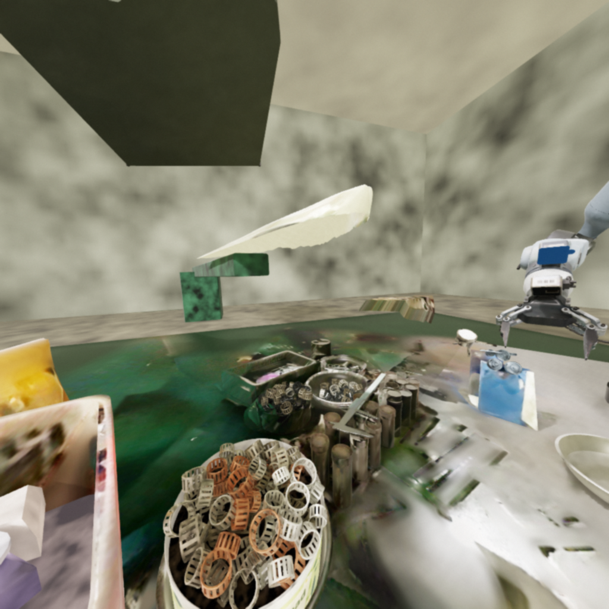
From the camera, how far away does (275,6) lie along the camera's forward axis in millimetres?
388

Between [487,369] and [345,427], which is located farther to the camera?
[487,369]

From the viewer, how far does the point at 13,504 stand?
0.20 meters

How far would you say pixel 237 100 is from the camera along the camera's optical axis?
0.60m

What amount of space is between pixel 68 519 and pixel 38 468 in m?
0.06

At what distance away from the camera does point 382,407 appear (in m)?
0.58

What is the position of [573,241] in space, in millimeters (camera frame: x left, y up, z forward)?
(-691, 163, 570)

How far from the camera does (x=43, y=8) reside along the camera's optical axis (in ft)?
1.25

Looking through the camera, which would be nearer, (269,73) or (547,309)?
(547,309)

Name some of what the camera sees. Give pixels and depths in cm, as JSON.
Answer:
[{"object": "blue stand", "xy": [498, 398], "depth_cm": 66.6}, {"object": "bearing cage", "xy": [216, 504], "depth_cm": 28.3}, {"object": "grey-brown cylinder", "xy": [344, 464], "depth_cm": 40.7}]

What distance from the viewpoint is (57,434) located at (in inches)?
9.57

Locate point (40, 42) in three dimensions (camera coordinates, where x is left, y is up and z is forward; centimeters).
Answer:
(51.7, 51.3, 43.4)

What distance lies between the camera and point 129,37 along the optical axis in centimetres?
43.0

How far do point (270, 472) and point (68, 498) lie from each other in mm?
241

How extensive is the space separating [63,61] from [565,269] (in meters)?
1.17

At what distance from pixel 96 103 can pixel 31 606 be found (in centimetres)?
93.7

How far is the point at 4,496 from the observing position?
0.21m

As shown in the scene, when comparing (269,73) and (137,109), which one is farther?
(137,109)
